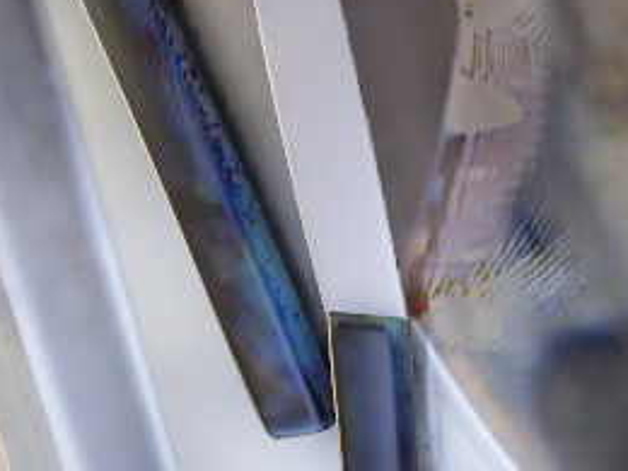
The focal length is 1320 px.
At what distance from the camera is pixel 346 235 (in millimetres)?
229

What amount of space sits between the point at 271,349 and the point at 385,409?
2.3 centimetres

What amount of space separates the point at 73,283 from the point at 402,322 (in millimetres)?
69

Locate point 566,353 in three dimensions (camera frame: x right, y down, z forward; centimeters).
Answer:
(4.9, 2.3, 25.5)

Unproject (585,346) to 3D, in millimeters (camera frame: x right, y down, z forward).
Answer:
(53, 22, 259)

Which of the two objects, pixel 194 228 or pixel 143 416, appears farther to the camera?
pixel 143 416

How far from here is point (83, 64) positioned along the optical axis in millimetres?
243

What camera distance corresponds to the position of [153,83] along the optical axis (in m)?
0.23

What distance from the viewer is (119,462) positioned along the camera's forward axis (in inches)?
10.74

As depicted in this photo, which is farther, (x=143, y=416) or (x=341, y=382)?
(x=143, y=416)

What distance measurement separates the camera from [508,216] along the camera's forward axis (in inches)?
10.12

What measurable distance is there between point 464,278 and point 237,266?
1.65 inches

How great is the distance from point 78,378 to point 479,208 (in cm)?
8.7

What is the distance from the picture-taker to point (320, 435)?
10.03 inches

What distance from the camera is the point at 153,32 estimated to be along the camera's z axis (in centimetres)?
22.5

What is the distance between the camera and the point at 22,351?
10.45 inches

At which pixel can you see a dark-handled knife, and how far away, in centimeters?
(361, 288), 23.2 centimeters
